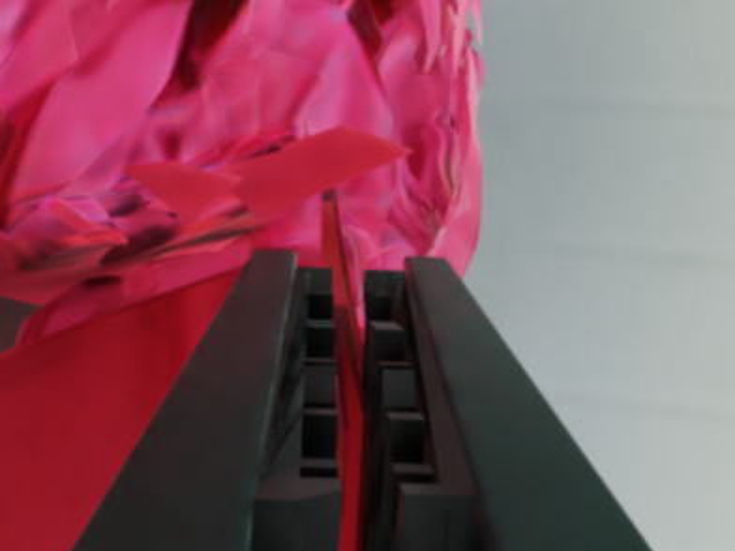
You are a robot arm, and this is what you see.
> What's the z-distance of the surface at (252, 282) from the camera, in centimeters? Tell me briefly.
Close to 7 cm.
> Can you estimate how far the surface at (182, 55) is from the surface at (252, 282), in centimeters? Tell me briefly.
approx 12 cm
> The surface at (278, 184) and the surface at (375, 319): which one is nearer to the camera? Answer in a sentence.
The surface at (375, 319) is closer.
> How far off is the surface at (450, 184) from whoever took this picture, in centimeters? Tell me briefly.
Estimated at 21 cm.
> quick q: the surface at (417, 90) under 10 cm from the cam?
no
